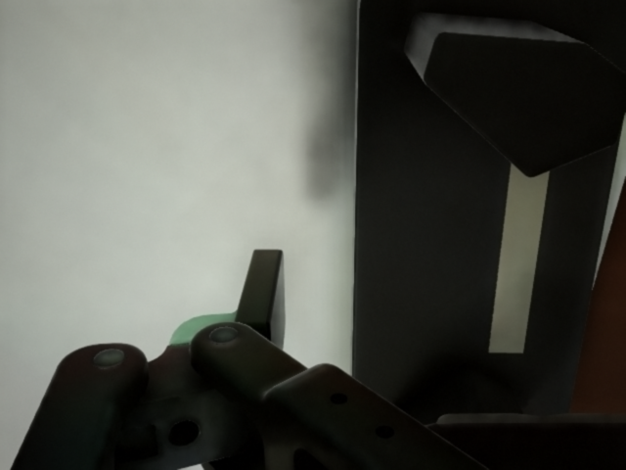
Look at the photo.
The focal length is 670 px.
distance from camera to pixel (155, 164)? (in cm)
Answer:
17.3 cm
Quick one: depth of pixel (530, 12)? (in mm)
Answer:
142 mm
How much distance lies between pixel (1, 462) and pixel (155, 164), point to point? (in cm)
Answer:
11.7 cm
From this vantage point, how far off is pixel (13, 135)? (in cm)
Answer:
17.1 cm
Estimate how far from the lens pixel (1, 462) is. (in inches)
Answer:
8.5 in
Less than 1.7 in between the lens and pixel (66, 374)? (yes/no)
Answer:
no
